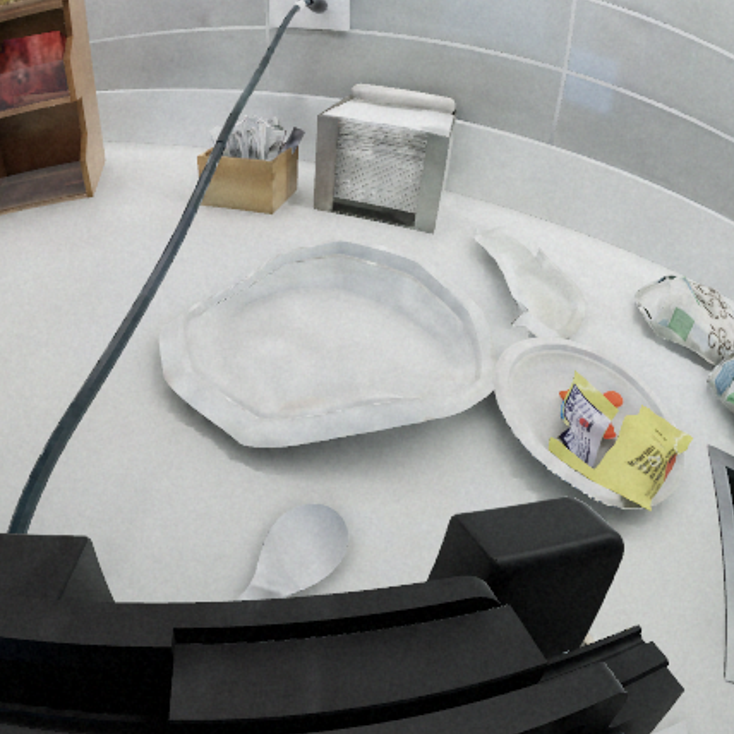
1. I want to know how far the large white plate at (268, 364) is from the camera.
A. 50.2cm
B. 29.4cm
B
2. I want to know how far the plastic spoon at (307, 541) is from the camera.
A. 39.9cm
B. 21.8cm
B
3. I want to know how far the napkin dispenser at (391, 158) is from the camera.
A. 25.0cm
B. 13.4cm
C. 7.2cm
D. 46.7cm
D
